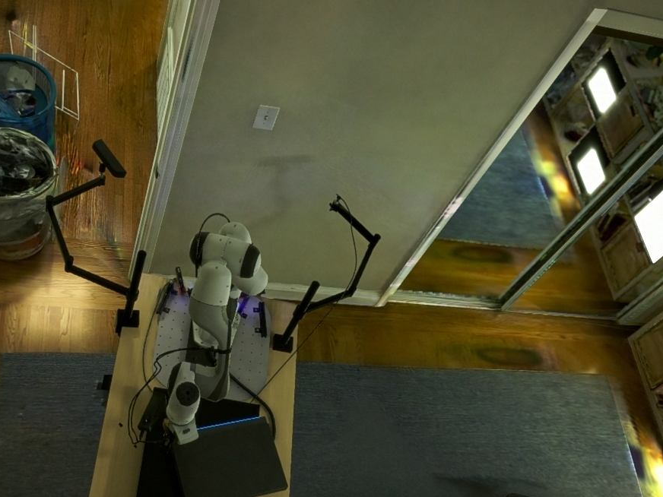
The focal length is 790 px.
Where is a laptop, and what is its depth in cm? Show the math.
Position in the image: (201, 470)
Edges: (177, 474), (277, 451)
Size in the image = sqrt((277 - 177)^2 + (474 - 451)^2) = 103 px
Actual size ≈ 34.7 cm
Depth = focal length * actual size / size in the image = 790 * 34.7 / 103 = 266.1 cm
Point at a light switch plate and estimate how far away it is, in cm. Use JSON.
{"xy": [268, 112], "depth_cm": 306.2}
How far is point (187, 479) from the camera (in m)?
2.52
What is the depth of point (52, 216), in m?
2.79
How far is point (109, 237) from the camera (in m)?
4.16
